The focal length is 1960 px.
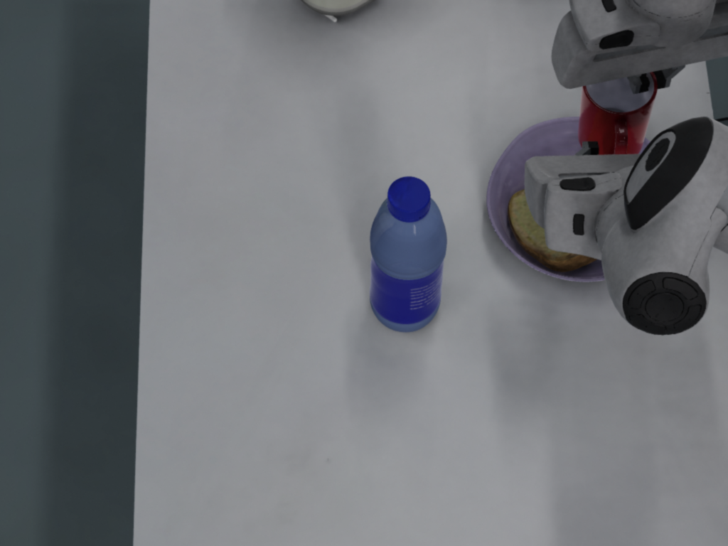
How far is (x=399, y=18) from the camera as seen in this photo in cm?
216.5

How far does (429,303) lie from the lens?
192.9 centimetres

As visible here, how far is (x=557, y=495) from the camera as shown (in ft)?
6.18

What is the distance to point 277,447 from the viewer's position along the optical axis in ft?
6.27

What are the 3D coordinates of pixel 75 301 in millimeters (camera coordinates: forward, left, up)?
(2748, 405, -40)

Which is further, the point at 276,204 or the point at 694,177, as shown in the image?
the point at 276,204

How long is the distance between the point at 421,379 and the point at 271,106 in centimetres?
36.3

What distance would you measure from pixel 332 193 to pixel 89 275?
80.3 cm

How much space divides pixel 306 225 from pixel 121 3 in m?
1.08

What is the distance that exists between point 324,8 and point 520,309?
0.42 meters

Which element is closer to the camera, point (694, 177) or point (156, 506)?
point (694, 177)

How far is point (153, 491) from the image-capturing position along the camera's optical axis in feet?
6.20

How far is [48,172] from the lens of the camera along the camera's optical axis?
9.364ft

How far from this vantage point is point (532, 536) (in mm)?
1864

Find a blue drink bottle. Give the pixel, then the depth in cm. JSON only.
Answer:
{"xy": [414, 297], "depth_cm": 190.8}

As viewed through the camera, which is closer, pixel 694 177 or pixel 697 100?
pixel 694 177

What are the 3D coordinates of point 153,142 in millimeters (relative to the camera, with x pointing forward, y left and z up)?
(2086, 225, 139)

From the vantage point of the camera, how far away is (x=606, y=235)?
1.71 metres
